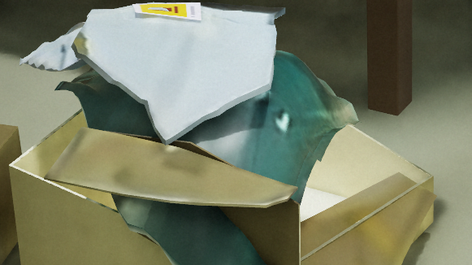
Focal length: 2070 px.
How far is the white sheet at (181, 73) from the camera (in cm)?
241.5
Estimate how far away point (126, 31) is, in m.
2.45
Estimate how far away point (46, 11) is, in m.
3.34
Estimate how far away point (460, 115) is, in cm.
299.2
